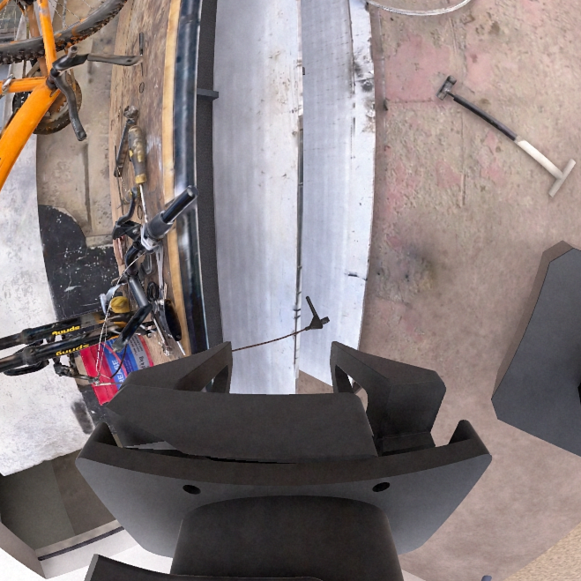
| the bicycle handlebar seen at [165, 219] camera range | 0.45 m |
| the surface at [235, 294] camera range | 1.05 m |
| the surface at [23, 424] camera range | 0.67 m |
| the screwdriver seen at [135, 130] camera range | 0.47 m |
